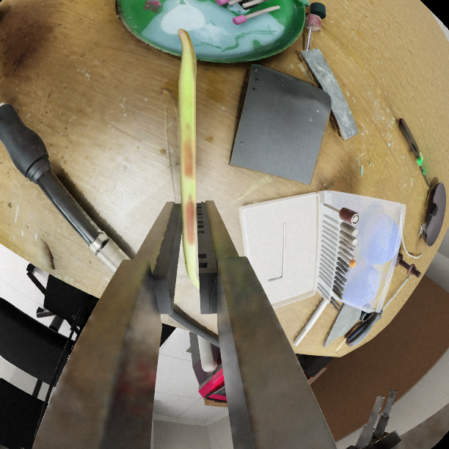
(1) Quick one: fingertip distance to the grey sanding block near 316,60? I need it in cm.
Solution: Roughly 14.0 cm.
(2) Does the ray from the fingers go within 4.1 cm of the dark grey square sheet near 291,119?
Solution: no
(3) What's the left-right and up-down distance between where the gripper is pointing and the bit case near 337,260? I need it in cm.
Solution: Just 10.7 cm right and 4.6 cm down.
